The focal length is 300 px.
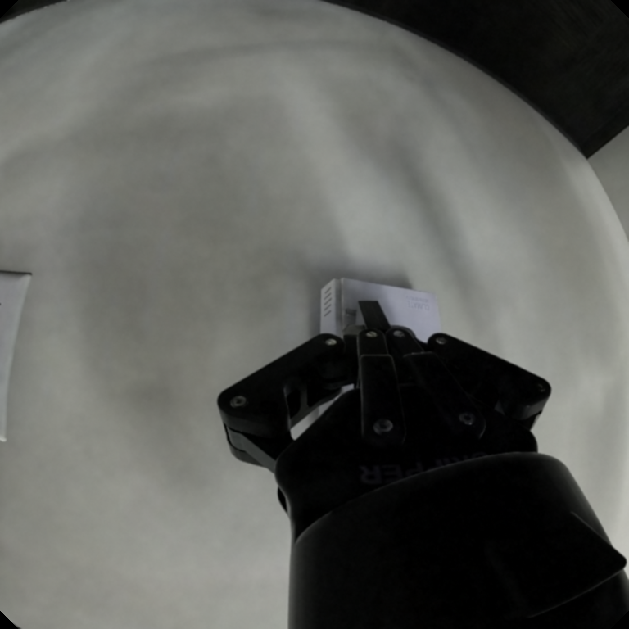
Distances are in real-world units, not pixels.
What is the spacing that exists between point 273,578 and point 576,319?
1.566 ft

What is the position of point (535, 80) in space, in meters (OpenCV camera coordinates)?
(0.861, -0.912, 0.670)

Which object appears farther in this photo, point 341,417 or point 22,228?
point 22,228

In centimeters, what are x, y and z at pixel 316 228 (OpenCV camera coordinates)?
(0.2, -6.6, 22.3)

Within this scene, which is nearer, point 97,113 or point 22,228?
point 22,228

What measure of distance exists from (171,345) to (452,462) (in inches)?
6.32

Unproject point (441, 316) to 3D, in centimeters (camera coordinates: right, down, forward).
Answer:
(10.5, 0.2, 23.3)

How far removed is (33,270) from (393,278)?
0.280 metres

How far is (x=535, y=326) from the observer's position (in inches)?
10.81

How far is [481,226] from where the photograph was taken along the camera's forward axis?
0.294m

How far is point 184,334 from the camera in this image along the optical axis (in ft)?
0.562

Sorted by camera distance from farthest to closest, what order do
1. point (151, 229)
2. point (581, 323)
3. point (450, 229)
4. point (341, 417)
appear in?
point (581, 323), point (450, 229), point (151, 229), point (341, 417)

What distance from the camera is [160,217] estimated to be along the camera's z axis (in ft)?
0.619

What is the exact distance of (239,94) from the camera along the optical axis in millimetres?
255

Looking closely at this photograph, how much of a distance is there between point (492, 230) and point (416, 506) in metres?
0.351

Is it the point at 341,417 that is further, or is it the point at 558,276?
the point at 558,276

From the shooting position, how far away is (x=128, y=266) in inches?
6.77

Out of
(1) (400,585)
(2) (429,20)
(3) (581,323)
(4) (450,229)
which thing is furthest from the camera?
(2) (429,20)

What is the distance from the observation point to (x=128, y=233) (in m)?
0.178

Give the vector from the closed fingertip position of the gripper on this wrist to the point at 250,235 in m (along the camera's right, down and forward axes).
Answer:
(-0.077, -0.057, 0.032)

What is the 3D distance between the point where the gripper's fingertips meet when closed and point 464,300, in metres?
0.131

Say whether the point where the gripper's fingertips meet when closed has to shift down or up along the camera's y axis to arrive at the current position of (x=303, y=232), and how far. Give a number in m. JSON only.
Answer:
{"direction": "up", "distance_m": 0.063}

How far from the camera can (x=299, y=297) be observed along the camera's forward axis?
0.201 m

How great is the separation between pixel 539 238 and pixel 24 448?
1.968 ft

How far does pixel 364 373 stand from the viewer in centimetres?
9.6

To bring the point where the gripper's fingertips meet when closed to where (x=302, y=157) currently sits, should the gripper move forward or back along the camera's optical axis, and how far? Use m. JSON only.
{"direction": "forward", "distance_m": 0.072}

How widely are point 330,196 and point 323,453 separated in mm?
214
